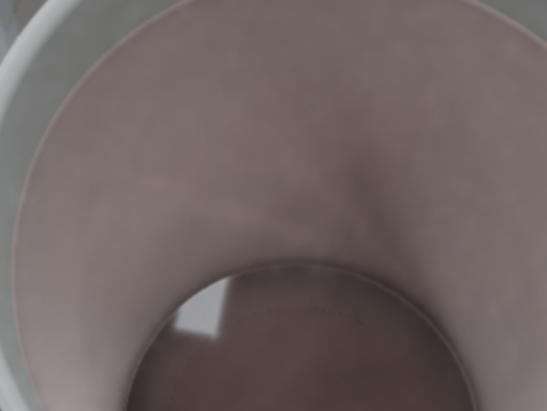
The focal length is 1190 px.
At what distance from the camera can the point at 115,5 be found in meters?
0.124

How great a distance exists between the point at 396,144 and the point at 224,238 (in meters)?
0.033

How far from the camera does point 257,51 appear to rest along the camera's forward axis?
145mm

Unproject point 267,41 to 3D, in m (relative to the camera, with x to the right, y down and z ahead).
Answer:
(-0.001, -0.020, 0.144)

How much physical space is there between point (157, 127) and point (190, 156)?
0.037 ft

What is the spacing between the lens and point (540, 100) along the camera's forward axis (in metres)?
0.137

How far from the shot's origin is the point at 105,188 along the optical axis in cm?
14.3

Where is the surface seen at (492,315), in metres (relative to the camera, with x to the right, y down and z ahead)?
(0.031, 0.016, 0.168)

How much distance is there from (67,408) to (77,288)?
0.061 ft

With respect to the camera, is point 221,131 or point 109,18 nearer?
point 109,18

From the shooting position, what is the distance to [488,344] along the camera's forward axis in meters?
0.172

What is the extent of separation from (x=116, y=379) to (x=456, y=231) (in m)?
0.053

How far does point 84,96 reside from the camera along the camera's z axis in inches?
5.05

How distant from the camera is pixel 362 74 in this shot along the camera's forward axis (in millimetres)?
150

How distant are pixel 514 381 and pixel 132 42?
2.85 inches

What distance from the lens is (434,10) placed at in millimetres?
137

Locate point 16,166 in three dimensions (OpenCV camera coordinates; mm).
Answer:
(-26, -4, 118)

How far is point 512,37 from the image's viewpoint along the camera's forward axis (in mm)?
134

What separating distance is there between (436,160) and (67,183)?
0.051 meters

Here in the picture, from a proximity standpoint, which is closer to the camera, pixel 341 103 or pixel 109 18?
pixel 109 18
